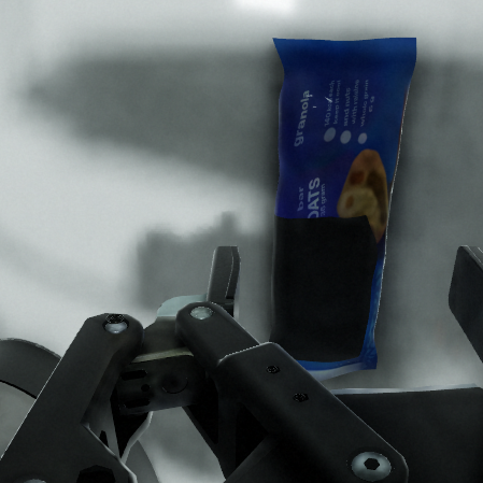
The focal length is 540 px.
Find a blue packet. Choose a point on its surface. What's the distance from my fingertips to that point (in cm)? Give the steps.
Where the fingertips would meet: at (345, 265), depth ≈ 17.0 cm
Blue packet: at (350, 130), depth ≈ 18.8 cm
Forward = object depth − fingertip depth = 18.8 − 17.0 = 1.8 cm
Right of the fingertips ≈ 0.6 cm
Down from the fingertips ≈ -4.6 cm
Distance = √(forward² + right² + down²) = √(1.8² + 0.6² + (-4.6)²) = 5.0 cm
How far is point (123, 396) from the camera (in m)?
0.114
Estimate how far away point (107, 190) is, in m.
0.213
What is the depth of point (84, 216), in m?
0.217
